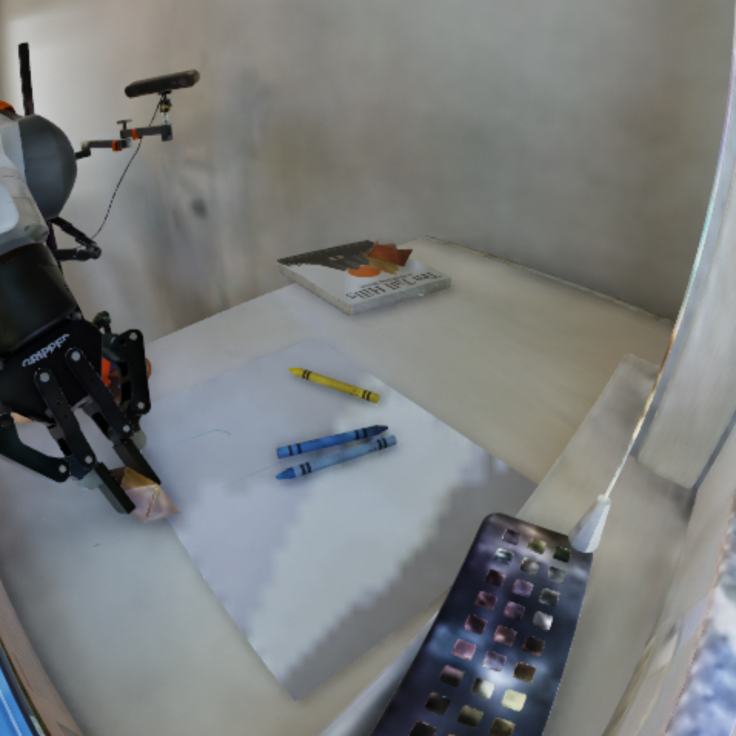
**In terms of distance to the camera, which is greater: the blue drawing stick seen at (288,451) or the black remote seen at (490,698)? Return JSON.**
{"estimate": "blue drawing stick"}

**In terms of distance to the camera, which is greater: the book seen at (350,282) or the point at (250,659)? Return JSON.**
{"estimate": "book seen at (350,282)"}

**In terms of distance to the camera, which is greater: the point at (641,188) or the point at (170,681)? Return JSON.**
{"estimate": "point at (641,188)"}

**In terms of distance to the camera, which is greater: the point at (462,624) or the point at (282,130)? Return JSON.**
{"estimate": "point at (282,130)"}

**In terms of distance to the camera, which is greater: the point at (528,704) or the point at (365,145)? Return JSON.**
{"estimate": "point at (365,145)"}

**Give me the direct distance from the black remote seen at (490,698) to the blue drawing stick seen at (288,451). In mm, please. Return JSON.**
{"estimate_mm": 240}

